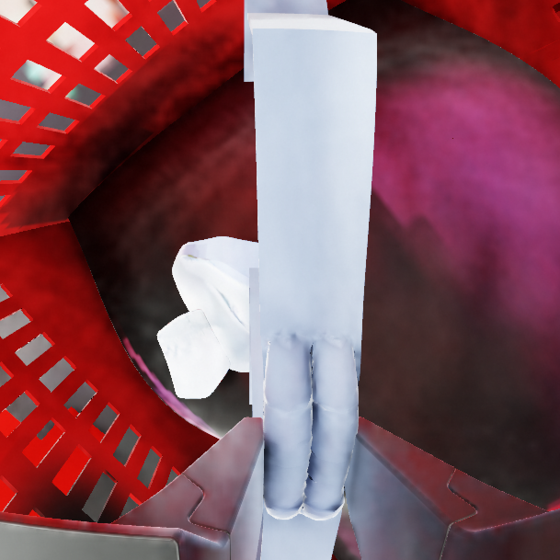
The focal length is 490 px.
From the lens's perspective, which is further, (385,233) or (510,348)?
(385,233)

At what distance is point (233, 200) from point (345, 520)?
10.24 inches

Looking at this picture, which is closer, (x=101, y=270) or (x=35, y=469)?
(x=35, y=469)

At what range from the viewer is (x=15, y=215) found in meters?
0.304

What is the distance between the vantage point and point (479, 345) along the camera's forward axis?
21.1 centimetres

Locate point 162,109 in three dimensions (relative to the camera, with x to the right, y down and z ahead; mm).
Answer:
(-89, -134, 360)

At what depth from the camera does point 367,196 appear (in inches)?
3.48

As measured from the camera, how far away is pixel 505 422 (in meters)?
0.210

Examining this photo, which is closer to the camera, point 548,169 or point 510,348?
point 510,348

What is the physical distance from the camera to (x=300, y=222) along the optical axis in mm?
89

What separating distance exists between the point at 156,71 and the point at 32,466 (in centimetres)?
24.2

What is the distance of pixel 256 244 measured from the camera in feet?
0.762

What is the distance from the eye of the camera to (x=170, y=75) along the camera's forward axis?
0.309 meters

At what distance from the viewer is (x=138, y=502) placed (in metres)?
0.261

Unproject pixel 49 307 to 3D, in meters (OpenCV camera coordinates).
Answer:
(-0.159, 0.017, 0.312)

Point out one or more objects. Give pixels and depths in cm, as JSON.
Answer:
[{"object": "fabric strip", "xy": [299, 203], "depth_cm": 8.8}]

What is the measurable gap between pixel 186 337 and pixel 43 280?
149 millimetres

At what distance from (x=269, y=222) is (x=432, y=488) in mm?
53
